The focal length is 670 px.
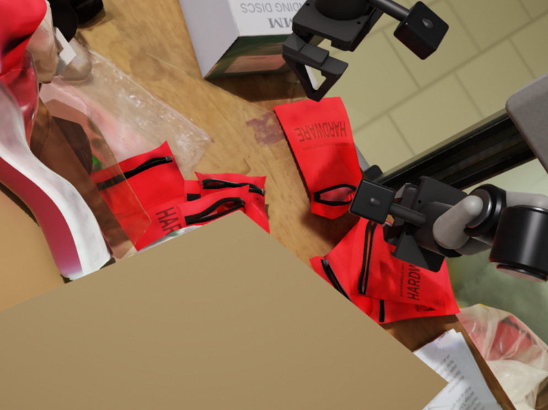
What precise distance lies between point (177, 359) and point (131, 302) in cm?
4.3

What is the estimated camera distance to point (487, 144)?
4.301 feet

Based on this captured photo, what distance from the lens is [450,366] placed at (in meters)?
1.048

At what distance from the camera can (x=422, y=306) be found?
103.8cm

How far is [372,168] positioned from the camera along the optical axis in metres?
1.699

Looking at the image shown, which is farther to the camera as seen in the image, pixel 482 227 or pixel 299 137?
pixel 299 137

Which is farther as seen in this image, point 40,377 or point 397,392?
point 397,392

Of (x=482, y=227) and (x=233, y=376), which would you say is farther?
(x=482, y=227)

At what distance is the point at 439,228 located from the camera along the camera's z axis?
73.0cm

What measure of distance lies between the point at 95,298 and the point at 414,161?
1173 mm

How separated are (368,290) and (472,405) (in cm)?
26.4

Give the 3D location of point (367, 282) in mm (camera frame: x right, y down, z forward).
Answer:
(134, 112, 969)

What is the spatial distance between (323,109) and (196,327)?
712mm

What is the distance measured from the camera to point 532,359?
5.105ft

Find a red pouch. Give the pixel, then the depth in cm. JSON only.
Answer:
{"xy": [335, 165], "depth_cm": 101.9}

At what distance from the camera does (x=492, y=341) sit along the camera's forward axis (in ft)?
5.156

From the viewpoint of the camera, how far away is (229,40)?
910mm

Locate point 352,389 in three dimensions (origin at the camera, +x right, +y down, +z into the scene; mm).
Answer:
(49, 115, 420)
